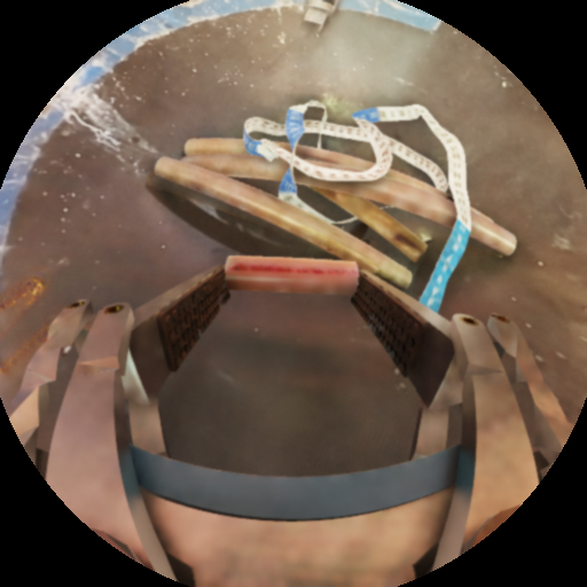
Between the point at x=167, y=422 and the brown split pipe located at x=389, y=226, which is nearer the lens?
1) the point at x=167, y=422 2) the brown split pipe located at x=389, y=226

1)

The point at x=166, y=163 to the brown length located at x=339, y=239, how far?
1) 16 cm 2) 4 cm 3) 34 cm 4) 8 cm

1)

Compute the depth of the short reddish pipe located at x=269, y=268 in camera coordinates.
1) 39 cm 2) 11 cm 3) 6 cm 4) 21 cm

2)

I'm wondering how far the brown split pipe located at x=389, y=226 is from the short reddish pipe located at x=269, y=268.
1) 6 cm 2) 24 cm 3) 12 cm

3)

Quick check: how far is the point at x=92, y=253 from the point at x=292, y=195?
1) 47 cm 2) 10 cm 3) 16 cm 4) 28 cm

3)

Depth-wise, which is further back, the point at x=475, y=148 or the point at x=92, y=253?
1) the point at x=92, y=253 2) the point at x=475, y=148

2)

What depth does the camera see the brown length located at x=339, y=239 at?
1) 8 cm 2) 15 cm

2)

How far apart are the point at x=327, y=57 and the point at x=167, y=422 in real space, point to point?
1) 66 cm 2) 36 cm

2)

